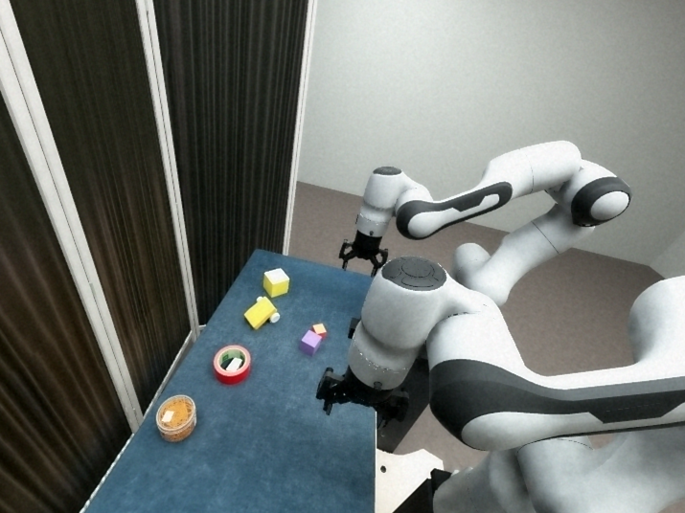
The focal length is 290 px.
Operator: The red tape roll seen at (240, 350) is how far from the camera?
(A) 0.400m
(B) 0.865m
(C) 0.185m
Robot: B
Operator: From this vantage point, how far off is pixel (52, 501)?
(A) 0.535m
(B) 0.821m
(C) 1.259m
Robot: B
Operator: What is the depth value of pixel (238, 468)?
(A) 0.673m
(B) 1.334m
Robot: A
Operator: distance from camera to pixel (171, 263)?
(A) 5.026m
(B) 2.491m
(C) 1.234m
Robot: C
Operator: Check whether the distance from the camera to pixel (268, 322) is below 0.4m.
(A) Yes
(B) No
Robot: B
